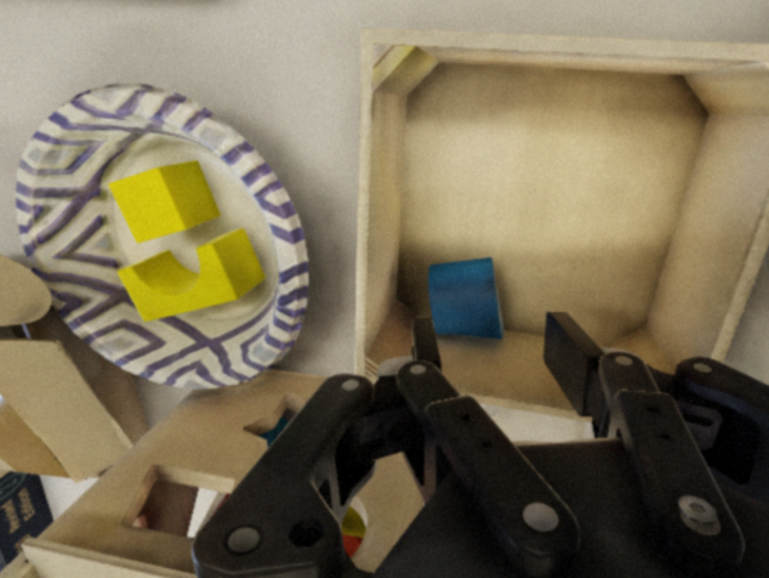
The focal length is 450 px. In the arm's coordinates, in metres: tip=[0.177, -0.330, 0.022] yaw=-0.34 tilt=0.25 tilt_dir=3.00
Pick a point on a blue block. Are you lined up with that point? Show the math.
Blue block: at (466, 286)
Going straight down, the gripper lands at: (489, 294)
Error right in the picture ≈ -0.010 m
Error up in the picture ≈ 0.003 m
Picture right, in the arm's axes = (cos(yaw), sin(yaw)) = (cos(-0.34), sin(-0.34)) = (0.943, -0.333)
Picture up, in the arm's axes = (-sin(yaw), cos(yaw)) = (0.333, 0.943)
Move = error right * picture right + error up * picture up = -0.010 * (0.943, -0.333) + 0.003 * (0.333, 0.943) = (-0.008, 0.006) m
Target = tip + move = (0.177, -0.330) + (-0.008, 0.006) = (0.169, -0.324) m
Length of the move = sqrt((-0.008)^2 + 0.006^2) = 0.010 m
Lined up (within 0.02 m)? 0.010 < 0.02, so yes
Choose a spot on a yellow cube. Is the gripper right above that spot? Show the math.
Yellow cube: at (172, 196)
Going straight down, the gripper lands at: (489, 294)
Error right in the picture ≈ -0.146 m
Error up in the picture ≈ 0.045 m
Picture right, in the arm's axes = (cos(yaw), sin(yaw)) = (cos(-0.34), sin(-0.34)) = (0.943, -0.333)
Picture up, in the arm's axes = (-sin(yaw), cos(yaw)) = (0.333, 0.943)
Move = error right * picture right + error up * picture up = -0.146 * (0.943, -0.333) + 0.045 * (0.333, 0.943) = (-0.123, 0.091) m
Target = tip + move = (0.177, -0.330) + (-0.123, 0.091) = (0.054, -0.239) m
Length of the move = sqrt((-0.123)^2 + 0.091^2) = 0.153 m
Lined up (within 0.02 m)? 0.153 >= 0.02, so no
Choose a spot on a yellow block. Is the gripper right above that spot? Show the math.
Yellow block: at (226, 272)
Going straight down, the gripper lands at: (489, 294)
Error right in the picture ≈ -0.125 m
Error up in the picture ≈ 0.009 m
Picture right, in the arm's axes = (cos(yaw), sin(yaw)) = (cos(-0.34), sin(-0.34)) = (0.943, -0.333)
Picture up, in the arm's axes = (-sin(yaw), cos(yaw)) = (0.333, 0.943)
Move = error right * picture right + error up * picture up = -0.125 * (0.943, -0.333) + 0.009 * (0.333, 0.943) = (-0.115, 0.050) m
Target = tip + move = (0.177, -0.330) + (-0.115, 0.050) = (0.062, -0.280) m
Length of the move = sqrt((-0.115)^2 + 0.050^2) = 0.125 m
Lined up (within 0.02 m)? 0.125 >= 0.02, so no
